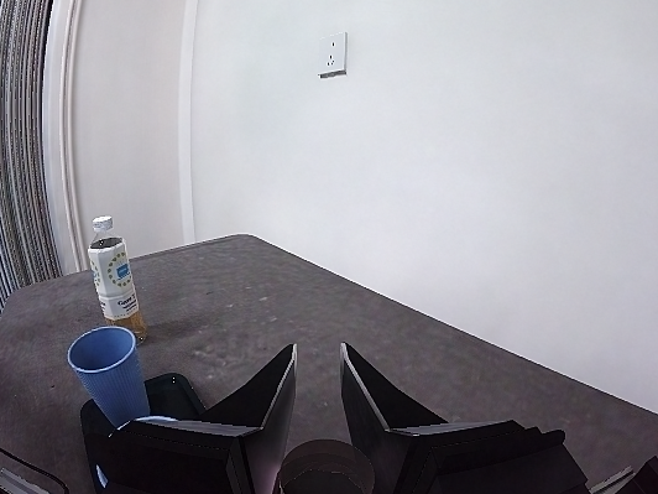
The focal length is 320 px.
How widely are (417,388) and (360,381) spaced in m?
0.357

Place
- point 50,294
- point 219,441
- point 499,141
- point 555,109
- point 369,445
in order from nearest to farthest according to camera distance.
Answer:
1. point 219,441
2. point 369,445
3. point 555,109
4. point 499,141
5. point 50,294

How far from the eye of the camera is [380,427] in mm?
68

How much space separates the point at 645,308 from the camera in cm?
28.4

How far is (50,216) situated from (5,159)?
354 millimetres

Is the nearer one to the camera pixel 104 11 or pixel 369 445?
pixel 369 445

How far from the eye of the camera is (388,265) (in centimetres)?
62.8

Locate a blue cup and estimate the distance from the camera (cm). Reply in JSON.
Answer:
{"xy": [92, 360], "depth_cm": 28.6}

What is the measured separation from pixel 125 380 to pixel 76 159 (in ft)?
3.954

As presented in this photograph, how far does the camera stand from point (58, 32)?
845 millimetres

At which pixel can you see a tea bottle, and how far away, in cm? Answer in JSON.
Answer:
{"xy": [113, 300], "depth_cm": 40.0}

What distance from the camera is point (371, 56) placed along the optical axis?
1.802ft

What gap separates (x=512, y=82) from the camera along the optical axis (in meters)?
0.377

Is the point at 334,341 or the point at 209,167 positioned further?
the point at 209,167

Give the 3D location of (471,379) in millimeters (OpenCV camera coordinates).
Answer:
(205, 188, 402)

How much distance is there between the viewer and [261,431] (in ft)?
0.203

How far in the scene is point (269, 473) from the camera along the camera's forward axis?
0.068 m

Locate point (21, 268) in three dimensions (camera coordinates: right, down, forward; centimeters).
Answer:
(-140.5, 8.8, 99.2)

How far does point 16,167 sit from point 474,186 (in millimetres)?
1647
